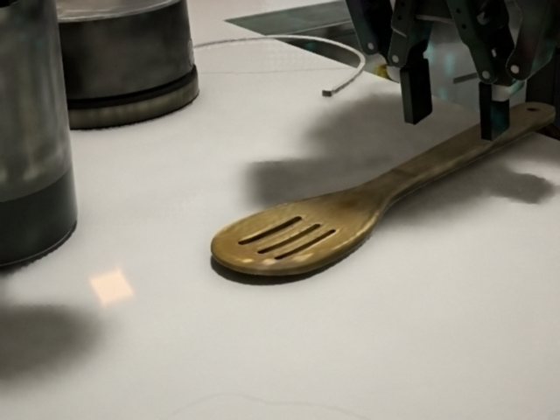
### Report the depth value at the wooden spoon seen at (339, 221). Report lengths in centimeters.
45.2 centimeters

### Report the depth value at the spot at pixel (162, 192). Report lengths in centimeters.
51.0 centimeters

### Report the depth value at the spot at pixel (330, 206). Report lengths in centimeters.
46.7 centimeters

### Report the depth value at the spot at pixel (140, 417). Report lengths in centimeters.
32.0 centimeters

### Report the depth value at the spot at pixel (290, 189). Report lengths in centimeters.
50.6 centimeters

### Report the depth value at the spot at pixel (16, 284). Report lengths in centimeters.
41.7 centimeters

